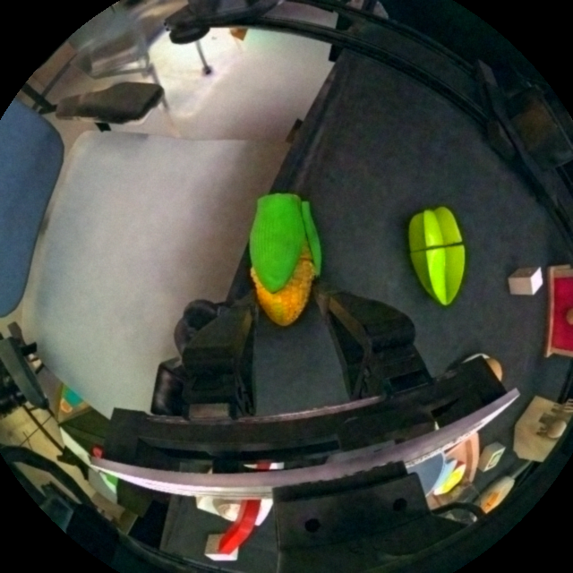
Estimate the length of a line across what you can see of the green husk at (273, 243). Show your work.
Actual size ≈ 3.2 cm
Opposite edges: (250, 243), (304, 243)
Size in the image = 304 - 250 = 54 px
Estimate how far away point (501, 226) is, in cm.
18.4
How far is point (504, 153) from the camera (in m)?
0.17
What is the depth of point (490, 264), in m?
0.18
